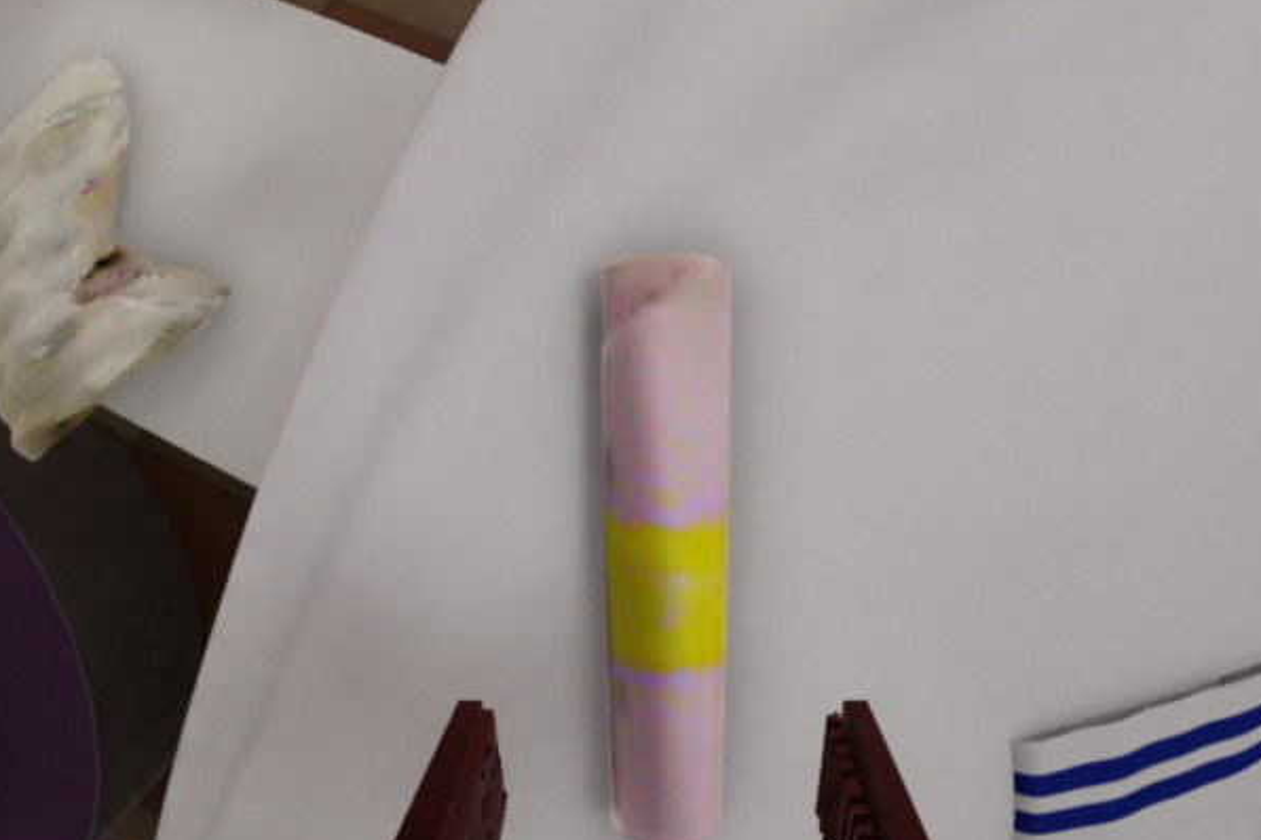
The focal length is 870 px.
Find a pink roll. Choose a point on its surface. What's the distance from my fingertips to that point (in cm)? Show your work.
Where the fingertips would meet: pixel (662, 761), depth: about 13.9 cm
Pink roll: pixel (655, 790), depth: about 22.1 cm
Ahead = object depth - fingertip depth = 22.1 - 13.9 = 8.2 cm
Right of the fingertips: about -0.2 cm
Down from the fingertips: about 3.0 cm
Straight-line distance = sqrt(ahead^2 + right^2 + down^2) = sqrt(8.2^2 + (-0.2)^2 + 3.0^2) = 8.7 cm
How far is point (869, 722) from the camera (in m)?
0.129
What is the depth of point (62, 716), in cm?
66.2
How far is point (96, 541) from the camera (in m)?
0.726
